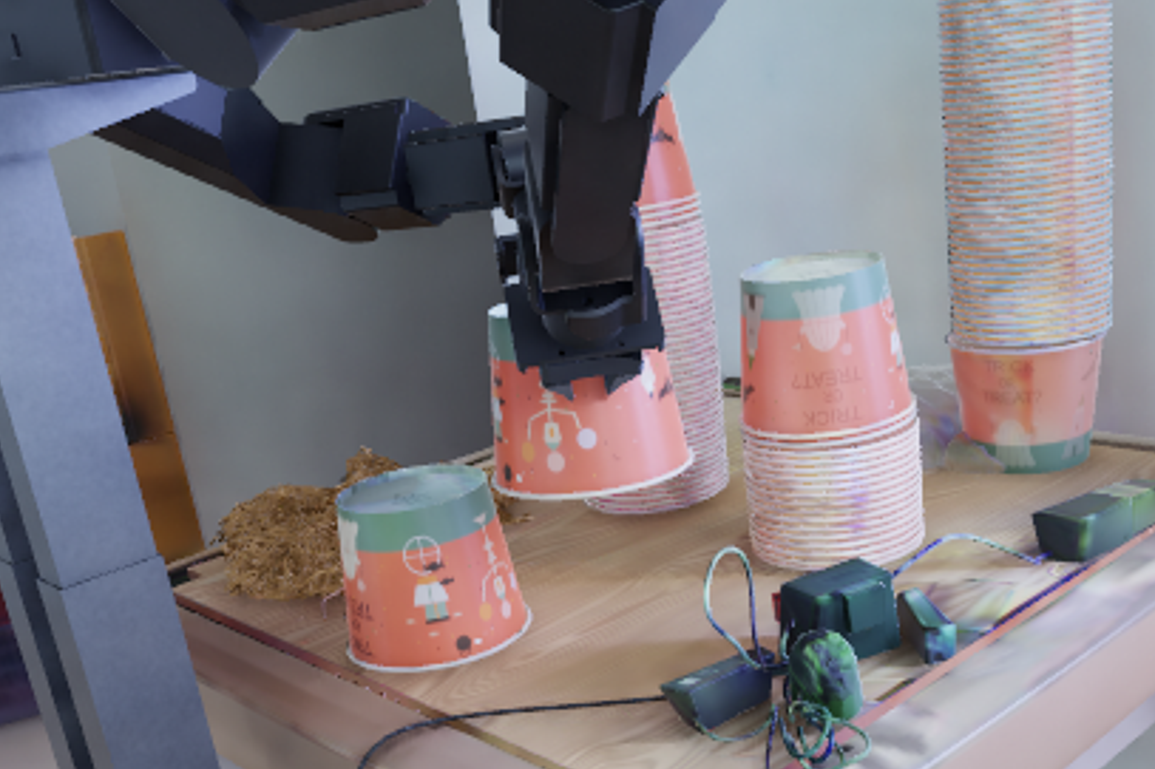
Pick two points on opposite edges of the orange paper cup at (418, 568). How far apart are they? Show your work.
Real size: about 14.0 cm
Edges: (343, 574), (510, 562)
Size in the image = sqrt((510 - 343)^2 + (574 - 562)^2) = 167 px
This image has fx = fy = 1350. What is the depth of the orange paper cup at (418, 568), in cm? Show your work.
Depth = focal length * real size / size in the image = 1350 * 14.0 / 167 = 113.2 cm
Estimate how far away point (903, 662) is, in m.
1.04
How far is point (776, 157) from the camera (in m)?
1.81
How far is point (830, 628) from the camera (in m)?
1.02
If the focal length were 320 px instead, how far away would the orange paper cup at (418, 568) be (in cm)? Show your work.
Depth = focal length * real size / size in the image = 320 * 14.0 / 167 = 26.8 cm
